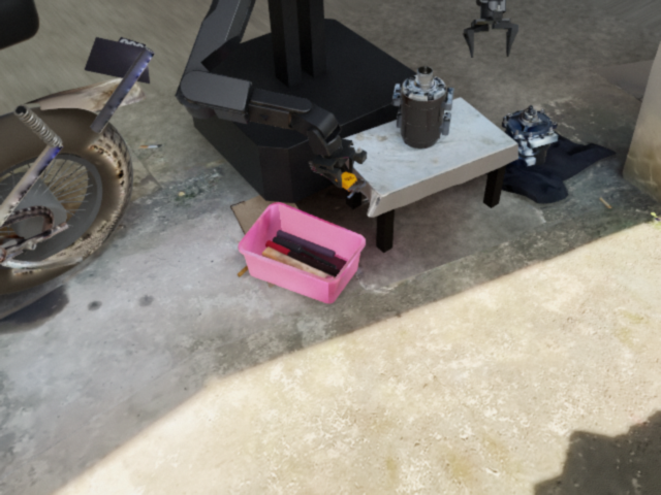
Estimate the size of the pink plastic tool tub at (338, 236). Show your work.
Actual span ≈ 31.5 cm
Edges: (247, 231), (354, 274)
Span in pixels = √((354 − 247)² + (274 − 231)²) = 115 px
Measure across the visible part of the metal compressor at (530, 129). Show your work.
Actual span ≈ 18.1 cm
Edges: (526, 109), (538, 164)
Span in pixels = √((538 − 526)² + (164 − 109)²) = 56 px
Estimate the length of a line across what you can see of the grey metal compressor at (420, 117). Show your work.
Actual span ≈ 23.1 cm
Edges: (417, 148), (426, 66)
Span in pixels = √((426 − 417)² + (148 − 66)²) = 82 px
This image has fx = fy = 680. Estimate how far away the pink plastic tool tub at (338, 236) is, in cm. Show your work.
Depth = focal length × actual span / span in pixels = 680 × 31.5 / 115 = 186.3 cm
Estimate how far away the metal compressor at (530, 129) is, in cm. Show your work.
Depth = focal length × actual span / span in pixels = 680 × 18.1 / 56 = 219.8 cm
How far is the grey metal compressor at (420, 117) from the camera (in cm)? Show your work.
Depth = focal length × actual span / span in pixels = 680 × 23.1 / 82 = 191.6 cm
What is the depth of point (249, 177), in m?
2.12
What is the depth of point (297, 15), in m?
2.09
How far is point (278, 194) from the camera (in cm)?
206.0
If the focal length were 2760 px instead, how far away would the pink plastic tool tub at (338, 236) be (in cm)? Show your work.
Depth = focal length × actual span / span in pixels = 2760 × 31.5 / 115 = 756.0 cm
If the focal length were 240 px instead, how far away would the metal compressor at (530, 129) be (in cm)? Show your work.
Depth = focal length × actual span / span in pixels = 240 × 18.1 / 56 = 77.6 cm
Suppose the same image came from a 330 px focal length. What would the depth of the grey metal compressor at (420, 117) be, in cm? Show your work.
Depth = focal length × actual span / span in pixels = 330 × 23.1 / 82 = 93.0 cm
